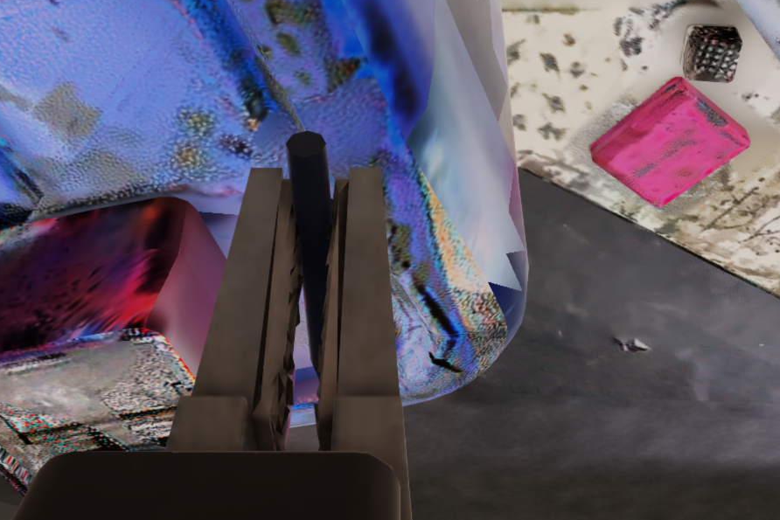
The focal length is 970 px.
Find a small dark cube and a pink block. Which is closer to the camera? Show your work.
Small dark cube: at (715, 48), depth: about 66.7 cm
Pink block: at (670, 163), depth: about 74.6 cm
Compare the depths: 66.7 < 74.6
Closer: small dark cube
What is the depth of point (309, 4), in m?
0.235
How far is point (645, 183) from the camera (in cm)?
76.2
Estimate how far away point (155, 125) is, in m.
0.266
